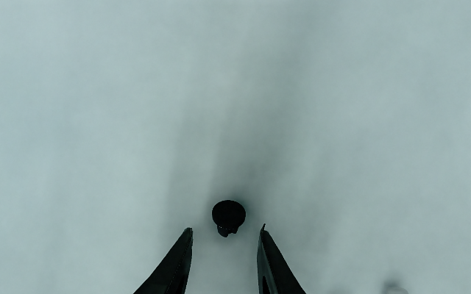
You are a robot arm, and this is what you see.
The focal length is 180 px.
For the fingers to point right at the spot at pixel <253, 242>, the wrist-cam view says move down.
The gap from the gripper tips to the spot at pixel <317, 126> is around 81 millimeters.
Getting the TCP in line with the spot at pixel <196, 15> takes 18 millimeters left and 107 millimeters up.
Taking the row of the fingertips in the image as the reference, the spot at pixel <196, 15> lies above it.
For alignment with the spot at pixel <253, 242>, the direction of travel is right.
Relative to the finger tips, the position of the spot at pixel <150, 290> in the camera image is lower.
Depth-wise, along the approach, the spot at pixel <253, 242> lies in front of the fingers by 11 millimeters.
